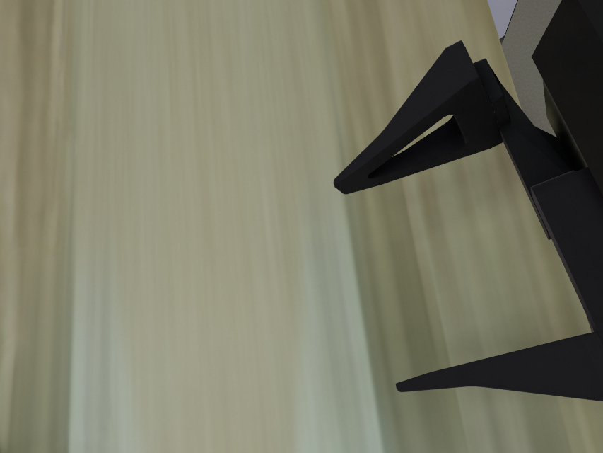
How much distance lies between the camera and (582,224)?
175 mm

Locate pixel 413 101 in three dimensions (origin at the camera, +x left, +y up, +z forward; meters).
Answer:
(-0.046, 0.050, 0.215)

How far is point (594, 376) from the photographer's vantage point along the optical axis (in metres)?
0.163

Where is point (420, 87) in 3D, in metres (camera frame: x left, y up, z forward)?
(-0.048, 0.055, 0.214)

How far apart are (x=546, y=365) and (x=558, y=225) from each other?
0.045 metres

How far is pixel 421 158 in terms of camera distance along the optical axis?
0.248 meters

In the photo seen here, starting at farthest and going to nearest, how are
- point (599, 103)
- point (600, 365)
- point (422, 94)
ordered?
point (422, 94) → point (600, 365) → point (599, 103)

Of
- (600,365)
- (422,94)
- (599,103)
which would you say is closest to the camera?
(599,103)

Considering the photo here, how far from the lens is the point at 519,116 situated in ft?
0.794

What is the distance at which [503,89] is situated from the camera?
242 millimetres

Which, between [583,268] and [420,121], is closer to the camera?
[583,268]

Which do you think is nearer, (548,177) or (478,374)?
(478,374)

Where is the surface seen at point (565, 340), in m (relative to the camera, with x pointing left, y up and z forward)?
(-0.083, -0.036, 0.169)

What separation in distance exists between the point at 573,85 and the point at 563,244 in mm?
65

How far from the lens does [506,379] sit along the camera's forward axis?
0.182 meters

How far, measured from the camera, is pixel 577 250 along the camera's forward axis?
174mm

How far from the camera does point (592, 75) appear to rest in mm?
120

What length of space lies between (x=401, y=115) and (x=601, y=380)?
118mm

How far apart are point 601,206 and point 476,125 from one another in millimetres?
72

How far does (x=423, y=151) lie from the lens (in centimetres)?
24.9

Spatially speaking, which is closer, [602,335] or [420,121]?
[602,335]

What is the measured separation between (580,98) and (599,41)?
0.58 inches
